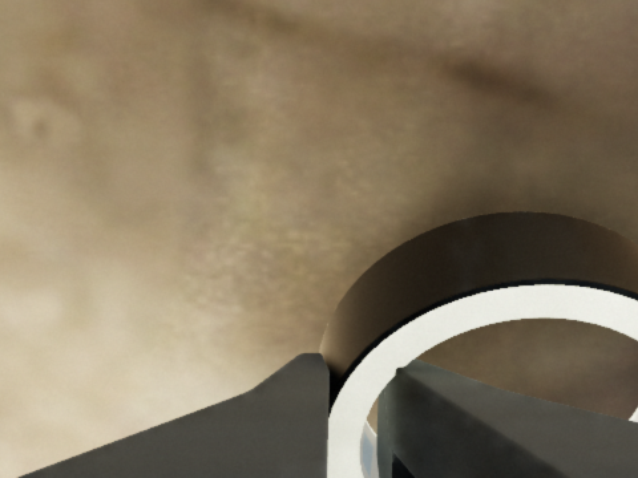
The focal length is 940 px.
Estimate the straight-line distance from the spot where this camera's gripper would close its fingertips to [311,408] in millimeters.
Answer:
47

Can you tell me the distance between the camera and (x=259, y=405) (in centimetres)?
7.4

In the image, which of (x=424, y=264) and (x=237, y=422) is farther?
(x=424, y=264)

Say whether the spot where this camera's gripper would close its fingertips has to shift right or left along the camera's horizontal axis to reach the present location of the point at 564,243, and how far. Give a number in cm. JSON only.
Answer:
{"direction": "right", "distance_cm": 2.2}

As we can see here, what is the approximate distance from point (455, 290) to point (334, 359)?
1.8 centimetres

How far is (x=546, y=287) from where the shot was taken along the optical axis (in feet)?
0.31

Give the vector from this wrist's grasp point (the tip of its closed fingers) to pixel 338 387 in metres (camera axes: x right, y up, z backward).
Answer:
(-0.002, 0.004, 0.017)

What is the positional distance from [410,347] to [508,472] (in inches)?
1.53

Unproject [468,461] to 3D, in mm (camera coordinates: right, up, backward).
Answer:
(11, -17, -71)

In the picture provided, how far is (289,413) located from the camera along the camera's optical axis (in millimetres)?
70

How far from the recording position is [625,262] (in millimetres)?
102

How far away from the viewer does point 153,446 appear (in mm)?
58

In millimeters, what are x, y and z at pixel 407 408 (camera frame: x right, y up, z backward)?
(9, -17, -94)

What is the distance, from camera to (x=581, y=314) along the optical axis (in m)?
0.10

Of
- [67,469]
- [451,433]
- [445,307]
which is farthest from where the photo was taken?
[445,307]

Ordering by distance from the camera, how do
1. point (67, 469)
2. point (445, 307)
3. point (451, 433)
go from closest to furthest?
point (67, 469) < point (451, 433) < point (445, 307)

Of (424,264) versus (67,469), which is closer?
(67,469)

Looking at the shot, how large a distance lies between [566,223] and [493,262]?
0.49 inches

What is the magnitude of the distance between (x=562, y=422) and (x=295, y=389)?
25 millimetres

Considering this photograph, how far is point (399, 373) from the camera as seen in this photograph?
3.86 inches

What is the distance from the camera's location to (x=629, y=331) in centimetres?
9.8

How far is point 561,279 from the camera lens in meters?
0.10

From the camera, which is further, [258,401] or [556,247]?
[556,247]

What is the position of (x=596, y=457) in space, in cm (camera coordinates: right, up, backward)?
(1.6, -1.3, -5.6)
